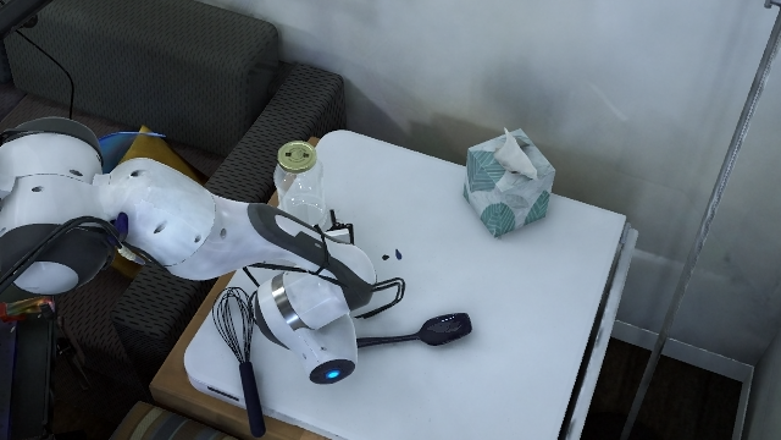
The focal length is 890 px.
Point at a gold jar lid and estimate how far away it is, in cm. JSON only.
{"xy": [298, 159], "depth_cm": 149.1}
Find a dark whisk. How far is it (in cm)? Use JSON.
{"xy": [253, 412], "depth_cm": 137.0}
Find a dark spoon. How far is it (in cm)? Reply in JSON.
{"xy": [453, 323], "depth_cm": 148.1}
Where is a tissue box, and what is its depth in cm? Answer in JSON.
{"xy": [513, 160], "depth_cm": 152.0}
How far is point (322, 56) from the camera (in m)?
1.952
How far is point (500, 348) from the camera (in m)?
1.466
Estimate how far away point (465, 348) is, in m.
1.465
